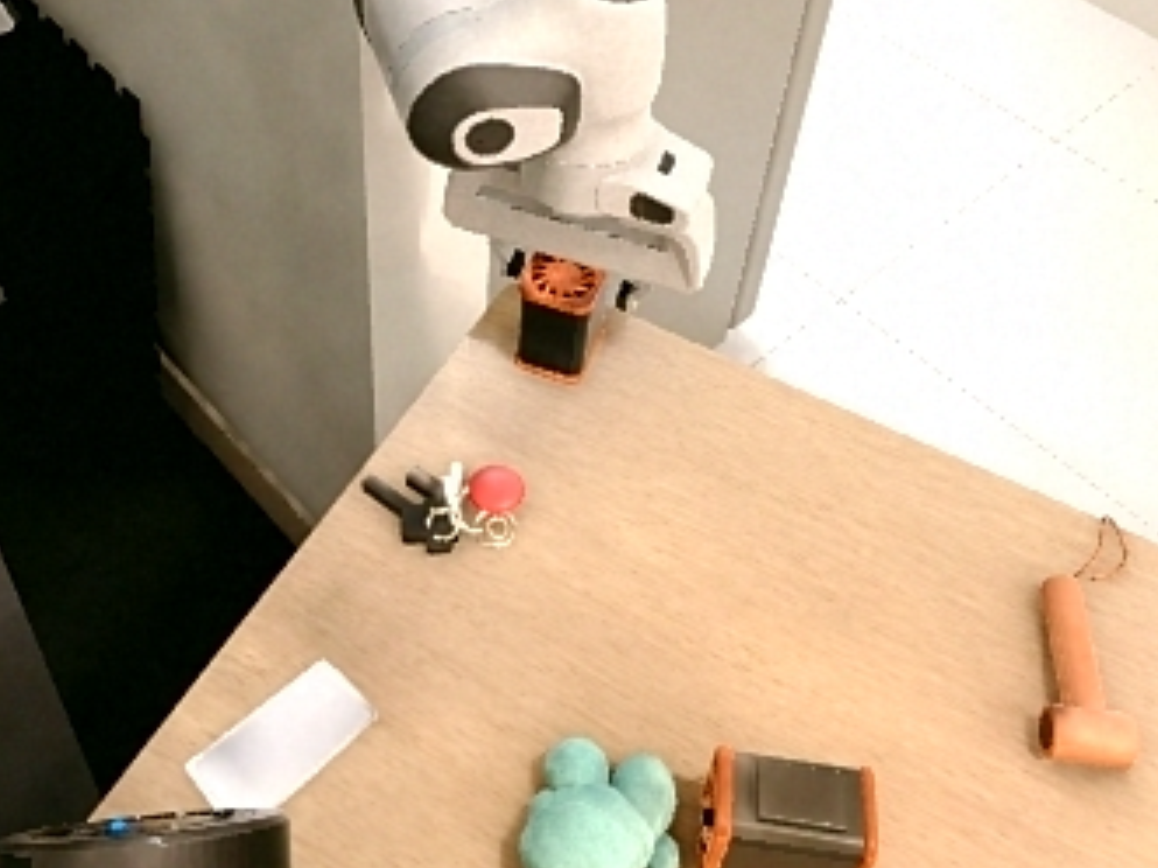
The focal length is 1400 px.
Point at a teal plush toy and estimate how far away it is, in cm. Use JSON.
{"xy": [599, 834], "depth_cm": 81.3}
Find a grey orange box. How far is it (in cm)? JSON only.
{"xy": [802, 838], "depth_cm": 79.0}
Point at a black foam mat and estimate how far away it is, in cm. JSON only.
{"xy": [8, 194], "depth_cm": 195.8}
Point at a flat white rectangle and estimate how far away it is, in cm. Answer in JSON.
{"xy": [267, 736], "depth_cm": 89.1}
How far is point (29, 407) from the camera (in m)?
2.003
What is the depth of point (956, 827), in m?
0.870
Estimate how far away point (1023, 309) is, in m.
2.213
